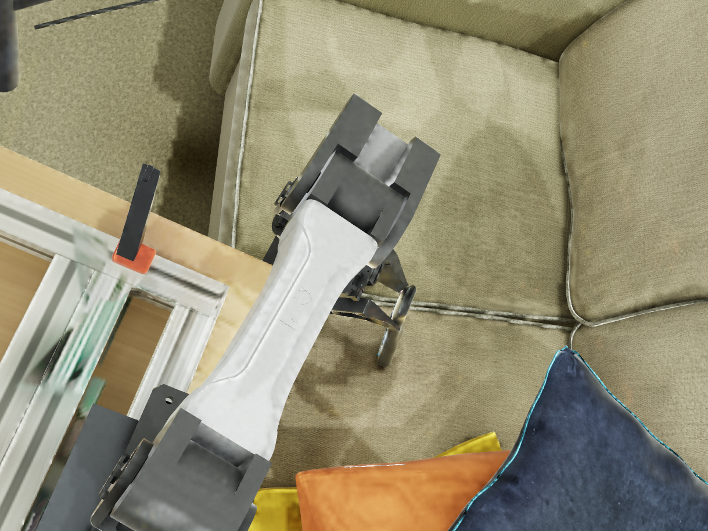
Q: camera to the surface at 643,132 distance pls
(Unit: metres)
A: The camera is 1.24 m from the surface at 643,132.
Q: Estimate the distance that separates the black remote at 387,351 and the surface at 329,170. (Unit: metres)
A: My estimate is 0.55 m.
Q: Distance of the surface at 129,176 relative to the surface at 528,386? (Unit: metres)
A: Estimated: 0.88 m.
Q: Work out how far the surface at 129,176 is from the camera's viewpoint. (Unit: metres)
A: 1.63 m or so.
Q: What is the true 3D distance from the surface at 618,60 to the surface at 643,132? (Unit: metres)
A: The distance is about 0.15 m.
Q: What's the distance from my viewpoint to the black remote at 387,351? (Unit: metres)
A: About 1.14 m from the camera.
